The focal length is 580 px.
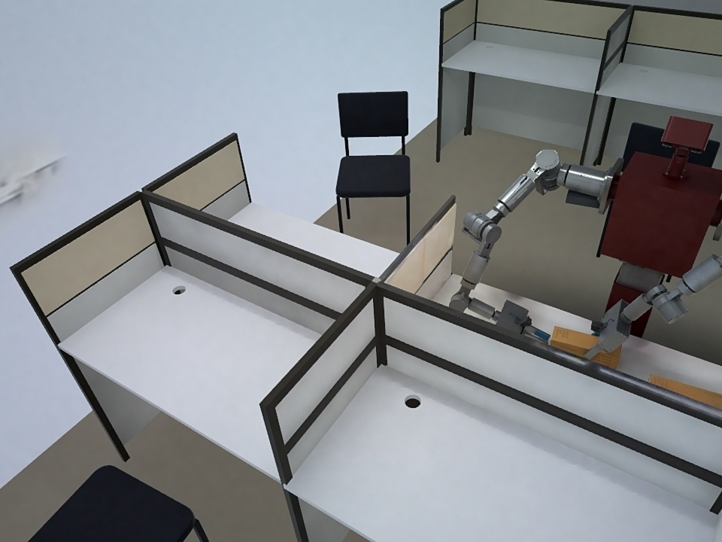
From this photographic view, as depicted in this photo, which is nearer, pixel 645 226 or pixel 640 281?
pixel 645 226

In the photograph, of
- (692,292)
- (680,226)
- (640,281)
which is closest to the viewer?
(692,292)

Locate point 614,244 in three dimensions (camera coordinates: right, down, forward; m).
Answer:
(0.811, -0.084, 1.804)

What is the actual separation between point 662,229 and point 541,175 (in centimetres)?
38.9

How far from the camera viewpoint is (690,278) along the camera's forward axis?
1.49m

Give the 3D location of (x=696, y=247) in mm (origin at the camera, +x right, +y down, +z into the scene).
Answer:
(987, -69, 1658)

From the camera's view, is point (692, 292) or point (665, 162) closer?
point (692, 292)

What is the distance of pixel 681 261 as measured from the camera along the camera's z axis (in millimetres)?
1708

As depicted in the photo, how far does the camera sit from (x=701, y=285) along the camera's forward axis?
1.47 metres

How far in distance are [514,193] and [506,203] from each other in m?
0.04

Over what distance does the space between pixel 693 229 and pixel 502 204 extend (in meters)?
0.55

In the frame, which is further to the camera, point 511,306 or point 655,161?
point 511,306

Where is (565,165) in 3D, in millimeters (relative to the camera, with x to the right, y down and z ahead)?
(668, -336, 1831)

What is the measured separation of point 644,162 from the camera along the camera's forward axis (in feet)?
5.64

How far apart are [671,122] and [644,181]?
0.19 metres

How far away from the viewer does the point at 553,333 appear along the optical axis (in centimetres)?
183.2

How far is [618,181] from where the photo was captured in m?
1.75

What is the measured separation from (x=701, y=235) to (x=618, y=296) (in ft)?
1.19

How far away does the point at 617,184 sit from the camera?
5.729ft

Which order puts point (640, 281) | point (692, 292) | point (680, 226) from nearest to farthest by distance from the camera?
point (692, 292) → point (680, 226) → point (640, 281)

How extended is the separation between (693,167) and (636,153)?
0.535ft

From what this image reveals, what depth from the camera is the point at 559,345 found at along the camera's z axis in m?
1.81

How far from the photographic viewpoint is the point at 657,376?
5.501 feet
